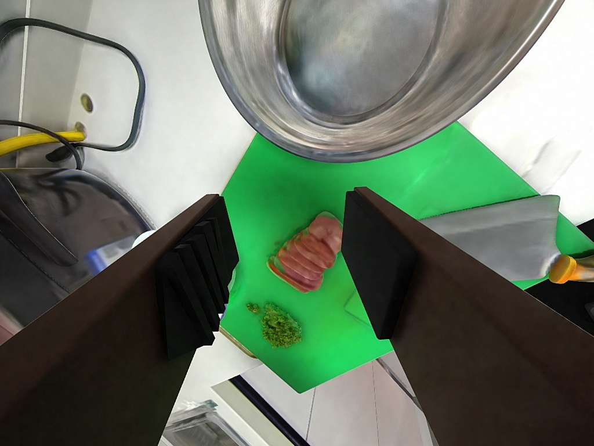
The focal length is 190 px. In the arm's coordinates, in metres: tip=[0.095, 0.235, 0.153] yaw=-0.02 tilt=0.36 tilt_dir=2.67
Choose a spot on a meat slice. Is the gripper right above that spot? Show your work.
Meat slice: at (333, 232)
Going straight down, the gripper lands at: (334, 176)
Error right in the picture ≈ 0.000 m
Error up in the picture ≈ -0.067 m
Picture right, in the arm's axes = (cos(yaw), sin(yaw)) = (cos(-0.02), sin(-0.02)) = (1.000, -0.020)
Picture up, in the arm's axes = (-sin(yaw), cos(yaw)) = (0.020, 1.000)
Move = error right × picture right + error up × picture up = 0.000 × (1.000, -0.020) + (-0.067) × (0.020, 1.000) = (-0.001, -0.067) m
Target = tip + move = (0.095, 0.235) + (-0.001, -0.067) = (0.094, 0.168) m
Distance to move = √((-0.001)² + (-0.067)²) = 0.067 m
Lined up (within 0.02 m)? 0.067 ≥ 0.02, so no
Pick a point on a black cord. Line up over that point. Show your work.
Black cord: at (15, 24)
Going straight down, the gripper lands at: (334, 176)
Error right in the picture ≈ -0.379 m
Error up in the picture ≈ 0.188 m
Picture right, in the arm's axes = (cos(yaw), sin(yaw)) = (cos(-0.02), sin(-0.02)) = (1.000, -0.020)
Picture up, in the arm's axes = (-sin(yaw), cos(yaw)) = (0.020, 1.000)
Move = error right × picture right + error up × picture up = -0.379 × (1.000, -0.020) + 0.188 × (0.020, 1.000) = (-0.375, 0.196) m
Target = tip + move = (0.095, 0.235) + (-0.375, 0.196) = (-0.280, 0.431) m
Distance to move = √((-0.375)² + 0.196²) = 0.423 m
Lined up to begin with (within 0.02 m)? 0.423 ≥ 0.02, so no
